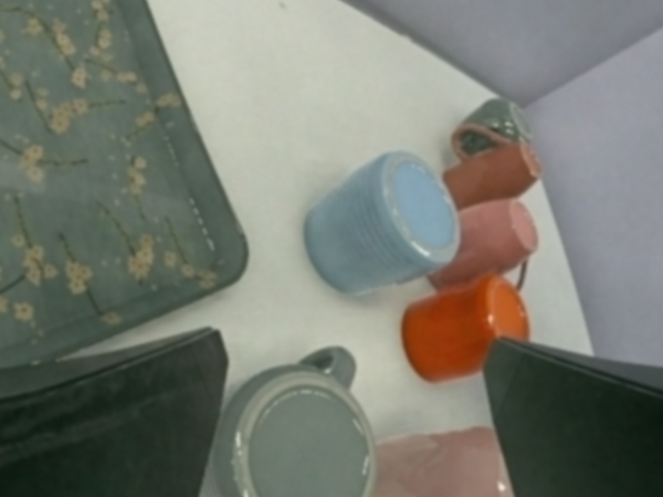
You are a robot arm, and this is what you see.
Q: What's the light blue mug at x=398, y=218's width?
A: 12.5 cm.
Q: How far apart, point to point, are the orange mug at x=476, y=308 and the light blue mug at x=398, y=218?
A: 11.1 cm.
